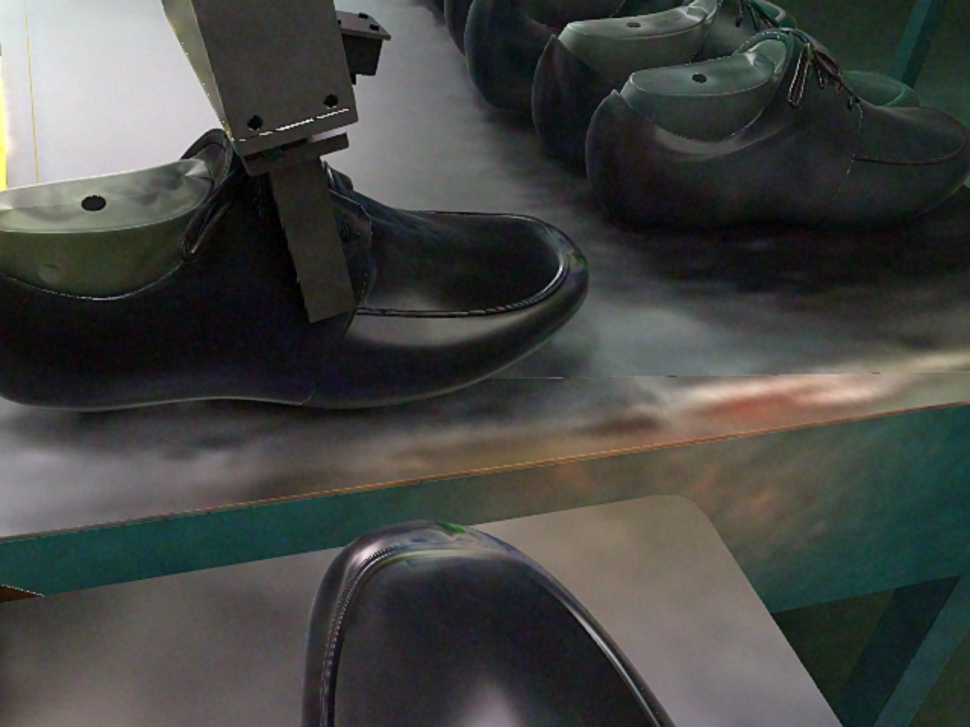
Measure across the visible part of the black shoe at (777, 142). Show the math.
Actual size: about 11.7 cm
Edges: (776, 225), (779, 29)
Size in pixels = sqrt((779 - 776)^2 + (225 - 29)^2) = 196 px
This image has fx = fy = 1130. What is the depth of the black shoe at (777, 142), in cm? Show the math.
Distance from the camera = focal length * actual size / size in pixels = 1130 * 11.7 / 196 = 67.5 cm
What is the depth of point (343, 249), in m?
0.472
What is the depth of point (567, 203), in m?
0.699
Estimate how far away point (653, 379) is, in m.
0.570
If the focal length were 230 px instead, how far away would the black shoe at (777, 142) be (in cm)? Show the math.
Distance from the camera = focal length * actual size / size in pixels = 230 * 11.7 / 196 = 13.7 cm
